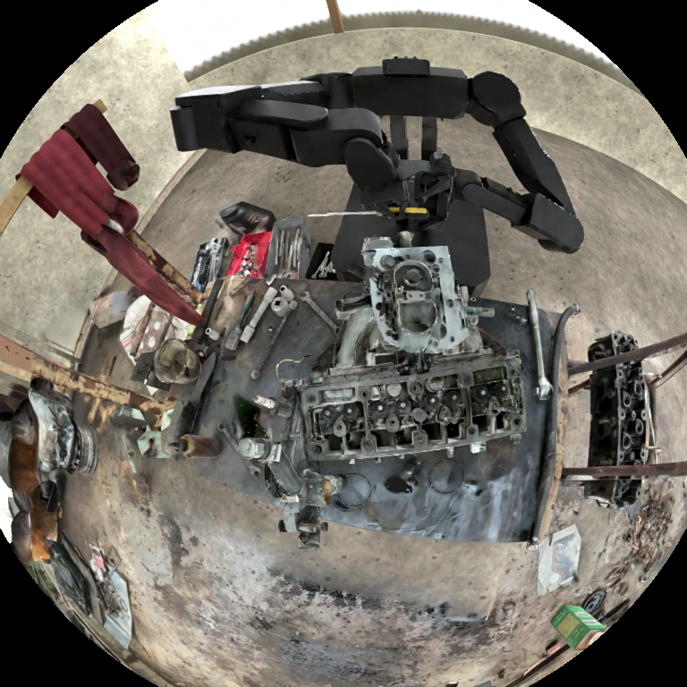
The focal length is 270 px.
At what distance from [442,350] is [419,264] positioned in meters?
0.105

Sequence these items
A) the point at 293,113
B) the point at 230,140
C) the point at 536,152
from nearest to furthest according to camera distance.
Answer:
1. the point at 293,113
2. the point at 230,140
3. the point at 536,152

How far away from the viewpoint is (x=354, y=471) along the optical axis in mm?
474

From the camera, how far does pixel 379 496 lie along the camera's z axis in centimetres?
44.8

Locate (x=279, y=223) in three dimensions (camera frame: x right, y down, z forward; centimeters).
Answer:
(-32.9, -61.9, 126.3)

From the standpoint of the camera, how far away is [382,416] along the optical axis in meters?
0.423

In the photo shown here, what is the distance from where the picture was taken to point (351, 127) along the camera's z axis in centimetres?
23.6

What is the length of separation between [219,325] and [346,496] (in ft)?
1.686

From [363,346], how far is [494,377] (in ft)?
0.764

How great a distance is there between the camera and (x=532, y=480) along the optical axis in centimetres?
39.2

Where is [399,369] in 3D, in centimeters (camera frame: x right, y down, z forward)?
(9.2, 4.3, 43.3)

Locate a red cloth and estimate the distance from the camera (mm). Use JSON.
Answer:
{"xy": [80, 193], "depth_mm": 263}

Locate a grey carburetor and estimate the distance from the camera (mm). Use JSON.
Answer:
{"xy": [428, 284], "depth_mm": 307}

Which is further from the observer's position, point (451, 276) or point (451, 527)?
point (451, 527)

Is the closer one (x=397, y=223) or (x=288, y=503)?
(x=288, y=503)

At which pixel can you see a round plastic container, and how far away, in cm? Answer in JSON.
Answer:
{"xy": [177, 369], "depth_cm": 57.9}

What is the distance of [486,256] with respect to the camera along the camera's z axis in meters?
0.874

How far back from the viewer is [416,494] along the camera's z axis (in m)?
0.437

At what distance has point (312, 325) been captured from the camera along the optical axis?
598 mm

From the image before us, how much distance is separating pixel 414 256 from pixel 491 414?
28.4cm
